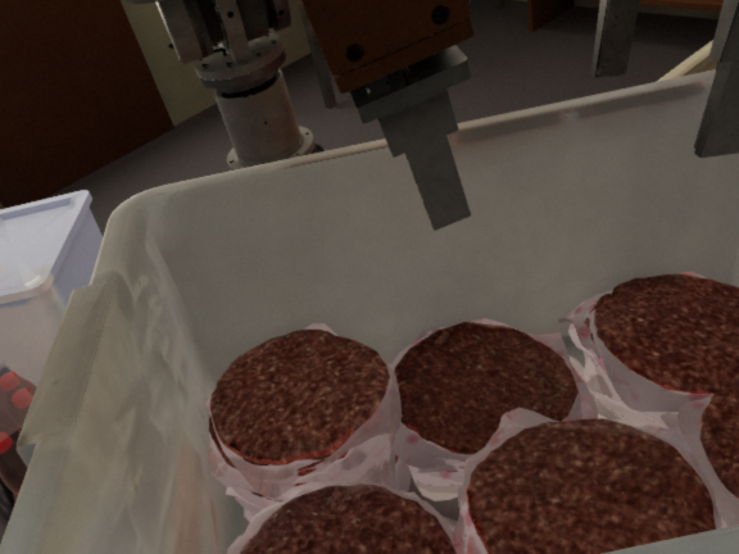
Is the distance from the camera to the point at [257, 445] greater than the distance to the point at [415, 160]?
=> Yes.
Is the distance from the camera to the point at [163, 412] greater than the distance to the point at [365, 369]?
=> No.
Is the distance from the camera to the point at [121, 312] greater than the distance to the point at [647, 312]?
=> No.
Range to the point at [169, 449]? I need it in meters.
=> 0.365 m.
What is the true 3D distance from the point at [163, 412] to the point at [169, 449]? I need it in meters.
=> 0.021 m.
